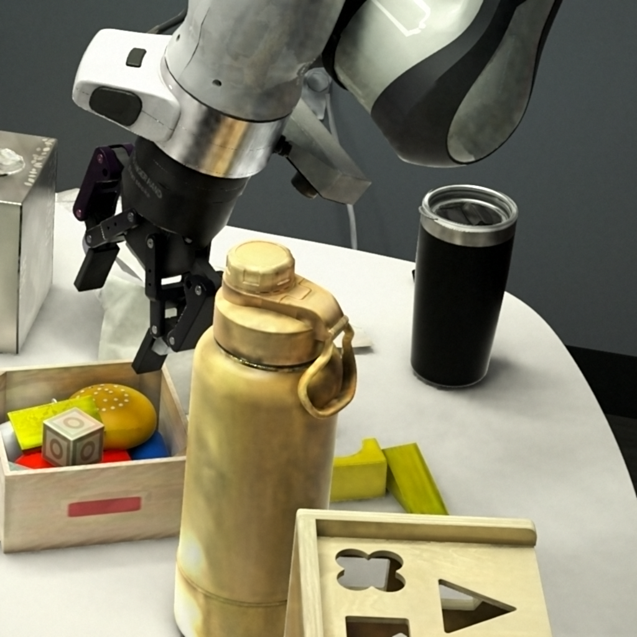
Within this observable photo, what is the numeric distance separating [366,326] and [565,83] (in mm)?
1158

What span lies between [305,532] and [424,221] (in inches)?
16.48

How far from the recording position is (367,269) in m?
1.772

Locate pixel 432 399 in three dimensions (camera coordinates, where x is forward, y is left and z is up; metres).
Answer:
(1.605, -0.086, -0.061)

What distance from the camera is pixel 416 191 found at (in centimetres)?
288.8

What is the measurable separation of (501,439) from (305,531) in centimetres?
39.0

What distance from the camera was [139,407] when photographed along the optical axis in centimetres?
146.4

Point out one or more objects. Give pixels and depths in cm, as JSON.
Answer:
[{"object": "yellow block", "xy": [371, 471], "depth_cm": 147.4}, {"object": "black tumbler", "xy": [456, 320], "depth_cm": 158.3}, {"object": "picture cube", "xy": [85, 446], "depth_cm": 139.6}]

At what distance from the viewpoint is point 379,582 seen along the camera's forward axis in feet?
4.606

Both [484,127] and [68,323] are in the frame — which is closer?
[484,127]

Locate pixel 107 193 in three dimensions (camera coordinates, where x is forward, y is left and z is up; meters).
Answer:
(1.423, 0.141, 0.084)

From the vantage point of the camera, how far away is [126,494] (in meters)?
1.397

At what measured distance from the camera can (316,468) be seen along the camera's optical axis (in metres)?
1.264

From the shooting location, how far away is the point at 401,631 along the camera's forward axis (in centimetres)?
126.0

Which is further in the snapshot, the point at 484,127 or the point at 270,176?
the point at 270,176

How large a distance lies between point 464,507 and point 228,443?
0.295m

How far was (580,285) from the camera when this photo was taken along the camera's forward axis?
114.43 inches
